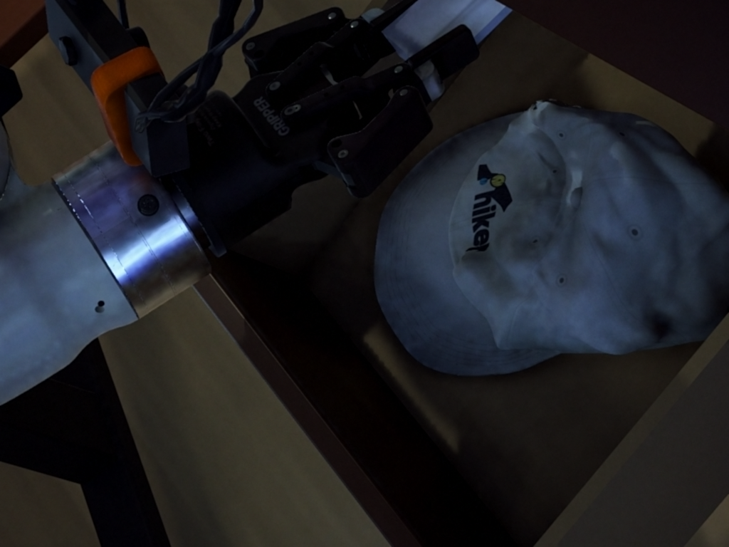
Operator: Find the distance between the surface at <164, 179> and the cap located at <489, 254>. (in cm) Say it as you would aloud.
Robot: Twenty centimetres.
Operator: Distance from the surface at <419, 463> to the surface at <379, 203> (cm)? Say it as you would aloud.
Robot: Nineteen centimetres.
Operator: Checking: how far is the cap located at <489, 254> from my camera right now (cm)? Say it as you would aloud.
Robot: One hundred fifty-two centimetres.
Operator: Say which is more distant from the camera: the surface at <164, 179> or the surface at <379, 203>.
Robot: The surface at <379, 203>.
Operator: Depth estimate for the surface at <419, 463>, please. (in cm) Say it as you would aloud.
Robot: One hundred fifty-three centimetres.
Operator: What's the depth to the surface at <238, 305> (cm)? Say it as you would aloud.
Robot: One hundred fifty-five centimetres.
